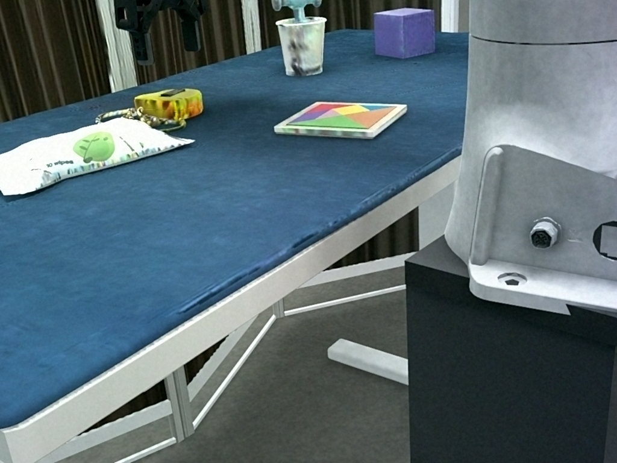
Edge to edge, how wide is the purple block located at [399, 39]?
3.9 inches
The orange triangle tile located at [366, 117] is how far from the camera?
32.9 inches
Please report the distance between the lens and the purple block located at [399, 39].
47.1 inches
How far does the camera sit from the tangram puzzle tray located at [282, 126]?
32.6 inches
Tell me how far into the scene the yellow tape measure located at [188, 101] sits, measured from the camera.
36.4 inches
